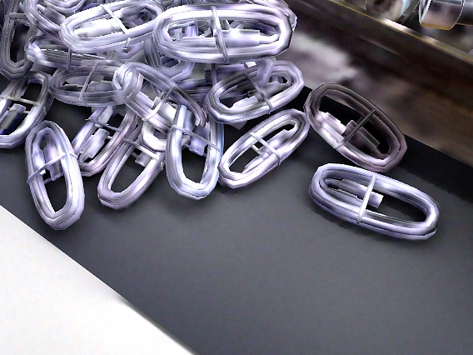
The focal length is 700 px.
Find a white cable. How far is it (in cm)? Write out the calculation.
Position in the image: (350, 192)
Edges: (312, 180), (438, 224)
Size in pixels = √((438 − 312)² + (224 − 180)²) = 133 px
Real size ≈ 7.2 cm
Distance = focal length × real size ÷ size in pixels = 700 × 7.2 ÷ 133 = 37.9 cm
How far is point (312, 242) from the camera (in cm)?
39.3
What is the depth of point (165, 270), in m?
0.39
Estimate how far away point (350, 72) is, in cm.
47.1
